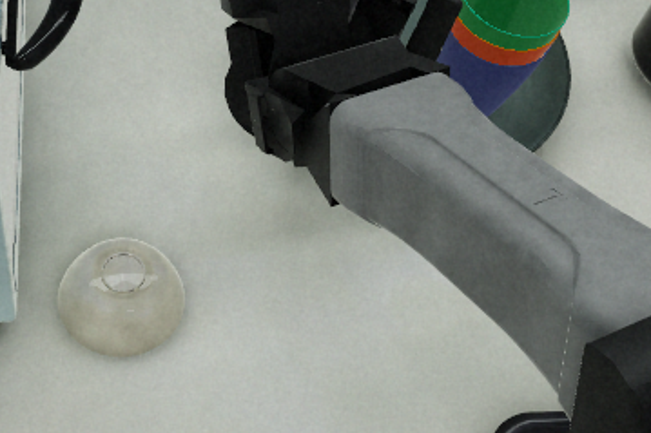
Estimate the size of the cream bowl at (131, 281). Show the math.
Actual size ≈ 7.7 cm
Opposite edges: (78, 342), (164, 255)
Size in pixels = √((164 - 78)² + (342 - 255)²) = 122 px
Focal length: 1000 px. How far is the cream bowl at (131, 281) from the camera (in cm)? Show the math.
Depth = focal length · actual size / size in pixels = 1000 · 7.7 / 122 = 63.1 cm
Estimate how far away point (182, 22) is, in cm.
78.9
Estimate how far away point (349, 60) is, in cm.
49.2
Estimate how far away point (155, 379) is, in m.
0.629
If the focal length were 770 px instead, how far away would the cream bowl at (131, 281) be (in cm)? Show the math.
Depth = focal length · actual size / size in pixels = 770 · 7.7 / 122 = 48.6 cm
